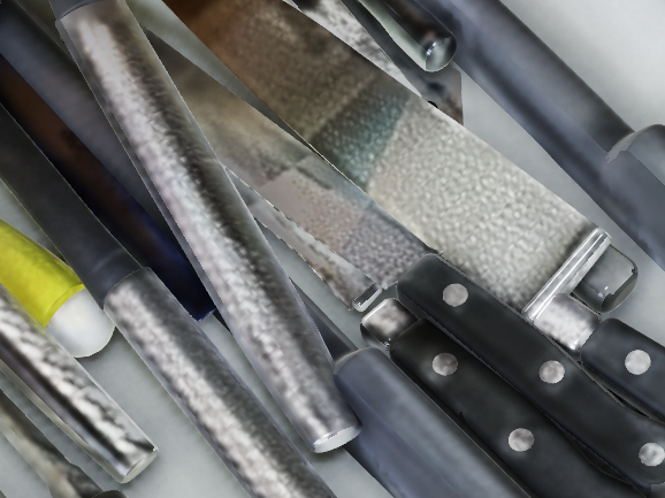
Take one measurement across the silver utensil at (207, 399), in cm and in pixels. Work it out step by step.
Real size ≈ 1.9 cm
Opposite edges: (187, 416), (239, 375)
Size in the image = √((239 - 187)² + (416 - 375)²) = 66 px
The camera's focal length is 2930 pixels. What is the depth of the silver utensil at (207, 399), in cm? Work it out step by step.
Depth = focal length × real size / size in the image = 2930 × 1.9 / 66 = 84.3 cm
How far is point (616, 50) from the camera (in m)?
0.93
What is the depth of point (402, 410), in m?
0.84
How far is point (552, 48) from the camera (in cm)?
93.3
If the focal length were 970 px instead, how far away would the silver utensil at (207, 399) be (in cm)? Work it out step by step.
Depth = focal length × real size / size in the image = 970 × 1.9 / 66 = 27.9 cm
